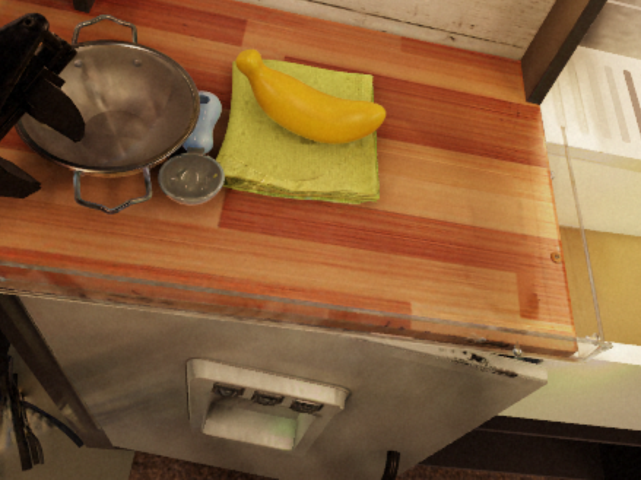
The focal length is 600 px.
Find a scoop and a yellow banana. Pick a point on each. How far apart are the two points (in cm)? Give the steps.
Scoop: pixel (193, 180), depth ≈ 35.2 cm
Yellow banana: pixel (359, 121), depth ≈ 36.7 cm
Difference in the image plane ≈ 10.4 cm
Depth difference = 36.7 − 35.2 = 1.5 cm
Distance = √(difference in the image plane² + depth difference²) = √(10.4² + 1.5²) = 10.5 cm
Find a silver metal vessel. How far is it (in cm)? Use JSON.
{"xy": [154, 99], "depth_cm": 37.3}
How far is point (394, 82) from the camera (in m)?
0.440
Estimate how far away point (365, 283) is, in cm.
34.5
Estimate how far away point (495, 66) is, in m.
0.477
